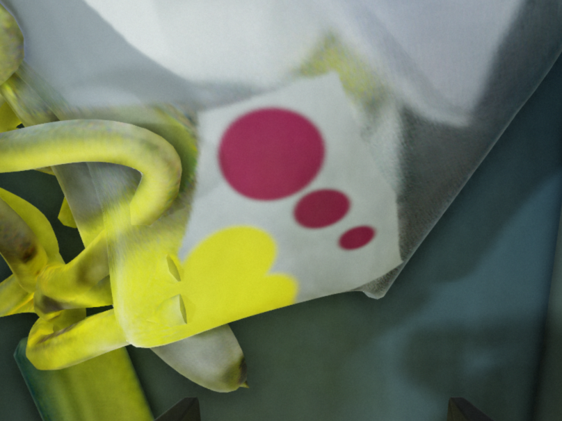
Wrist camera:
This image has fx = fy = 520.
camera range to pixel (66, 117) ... 96 mm
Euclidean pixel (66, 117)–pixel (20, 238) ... 27 mm
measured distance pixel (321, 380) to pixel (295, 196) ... 76 mm
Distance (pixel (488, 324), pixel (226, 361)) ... 87 mm
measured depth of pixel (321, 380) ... 156 mm
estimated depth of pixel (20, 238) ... 105 mm
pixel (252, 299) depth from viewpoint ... 105 mm
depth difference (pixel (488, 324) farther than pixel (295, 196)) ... 53 mm
